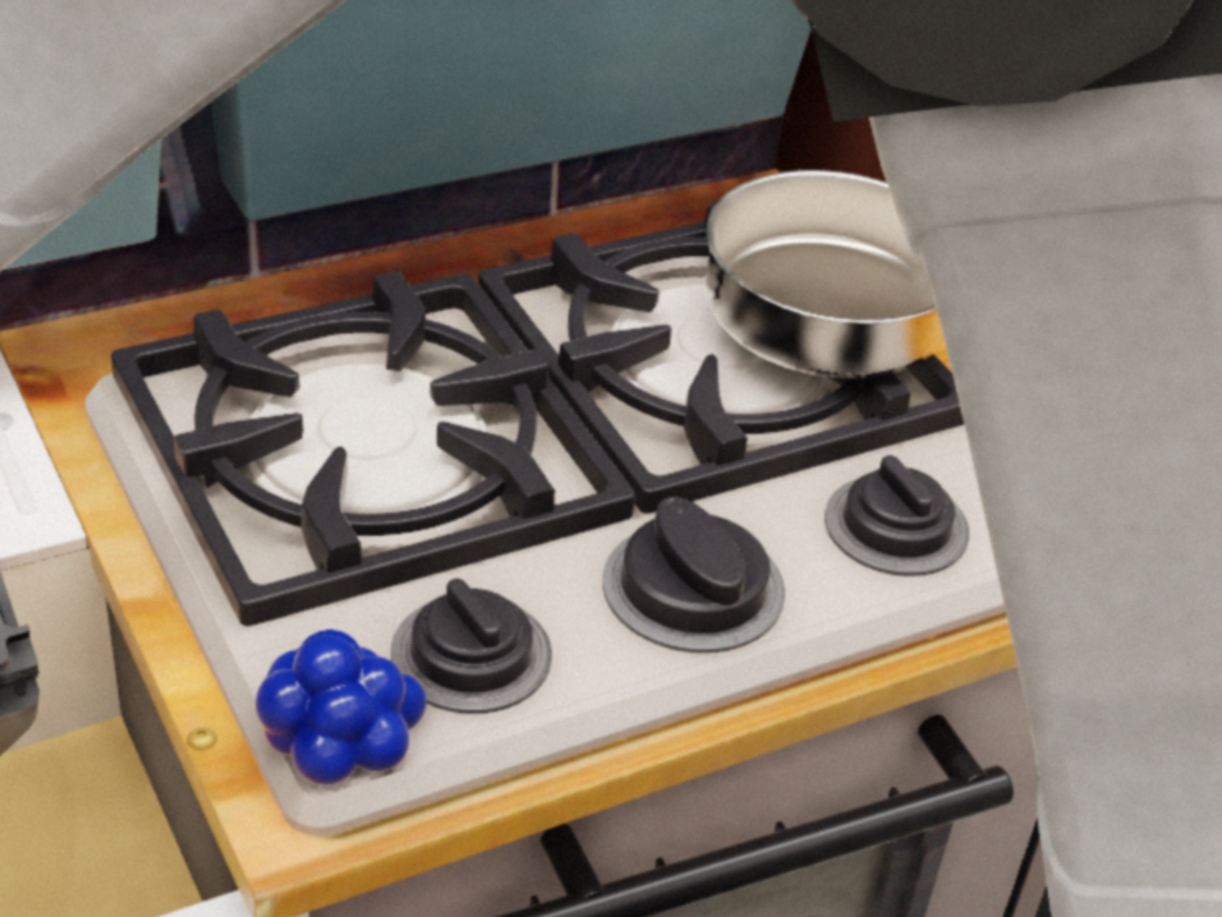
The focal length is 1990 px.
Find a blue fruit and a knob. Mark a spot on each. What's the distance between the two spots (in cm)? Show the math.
Blue fruit: at (306, 705), depth ~ 59.8 cm
Knob: at (488, 676), depth ~ 62.9 cm
Difference in the image plane ~ 5.3 cm
Depth difference = 62.9 - 59.8 = 3.1 cm
Total distance = sqrt(difference in the image plane**2 + depth difference**2) = sqrt(5.3**2 + 3.1**2) = 6.1 cm
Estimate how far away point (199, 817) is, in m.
0.654
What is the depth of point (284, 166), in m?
0.743
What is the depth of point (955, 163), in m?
0.295
